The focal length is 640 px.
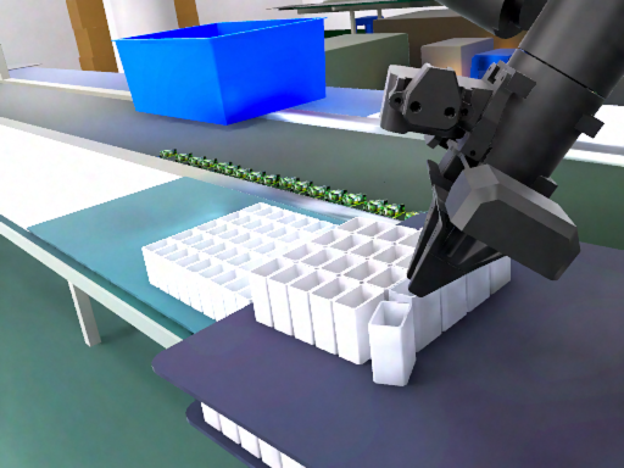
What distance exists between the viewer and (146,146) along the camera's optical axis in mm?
1602

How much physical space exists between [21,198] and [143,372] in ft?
2.991

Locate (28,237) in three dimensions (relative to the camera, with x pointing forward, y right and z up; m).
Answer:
(1.033, -0.458, -0.005)

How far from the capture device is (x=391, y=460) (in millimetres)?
387

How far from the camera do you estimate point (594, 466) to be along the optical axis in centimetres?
36.4

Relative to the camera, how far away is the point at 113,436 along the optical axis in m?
1.720

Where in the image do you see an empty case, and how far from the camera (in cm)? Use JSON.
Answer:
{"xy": [391, 368], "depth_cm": 45.0}

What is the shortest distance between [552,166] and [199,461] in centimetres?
143.4

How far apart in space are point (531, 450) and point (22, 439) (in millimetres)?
1715

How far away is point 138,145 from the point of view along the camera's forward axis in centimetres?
162.6

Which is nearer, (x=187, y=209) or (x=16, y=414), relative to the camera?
(x=187, y=209)

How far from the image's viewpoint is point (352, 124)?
4.950 ft

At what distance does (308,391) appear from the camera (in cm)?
46.0

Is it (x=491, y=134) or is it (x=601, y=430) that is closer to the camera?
(x=491, y=134)

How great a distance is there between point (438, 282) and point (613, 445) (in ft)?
0.455

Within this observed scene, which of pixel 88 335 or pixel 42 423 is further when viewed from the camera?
pixel 88 335

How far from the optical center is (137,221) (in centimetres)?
101.6

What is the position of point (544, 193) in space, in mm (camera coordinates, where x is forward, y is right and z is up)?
(363, 132, 23)
